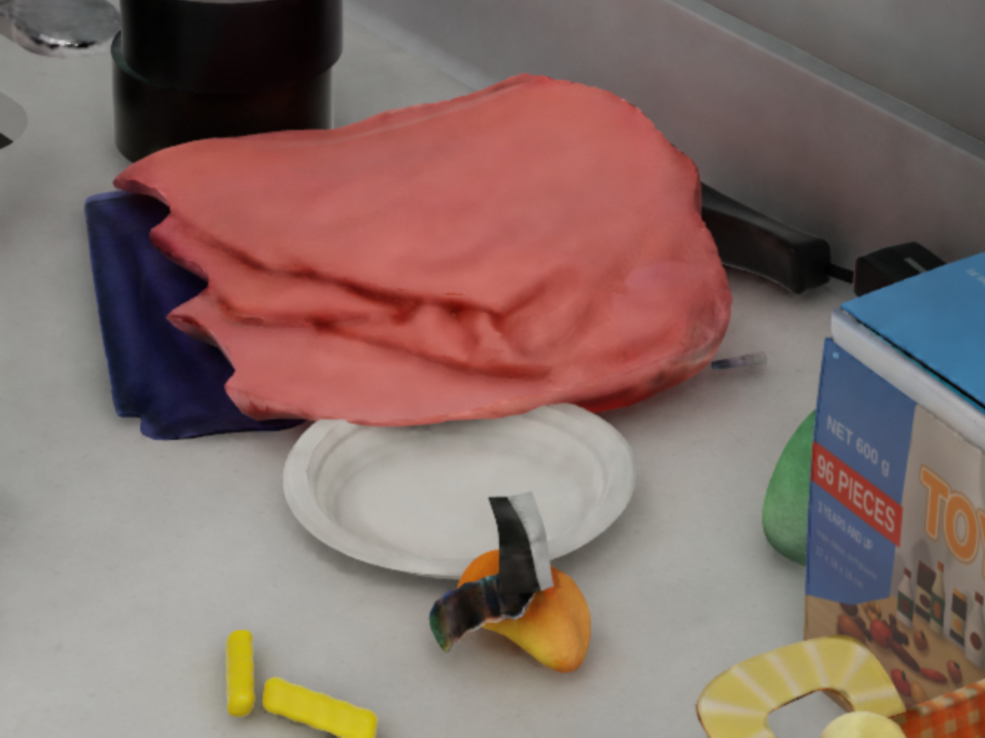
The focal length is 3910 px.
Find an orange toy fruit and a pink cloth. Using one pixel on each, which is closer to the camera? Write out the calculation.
Orange toy fruit: pixel (556, 625), depth: about 159.5 cm
Pink cloth: pixel (369, 232), depth: about 181.7 cm
Compare the depths: 159.5 < 181.7
Answer: orange toy fruit
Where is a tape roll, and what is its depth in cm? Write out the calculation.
Position in the image: (188, 2)
Edge pixels: (119, 5), (342, 0)
Apparent span = sqrt((342 - 119)^2 + (5 - 0)^2) = 223 px
Physical span: about 11.1 cm
Depth = focal length * physical span / apparent span = 3910 * 11.1 / 223 = 194.6 cm
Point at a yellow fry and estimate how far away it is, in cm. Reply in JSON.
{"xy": [235, 681], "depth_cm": 157.5}
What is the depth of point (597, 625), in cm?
163.5
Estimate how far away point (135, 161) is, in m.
1.990
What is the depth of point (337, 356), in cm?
176.8
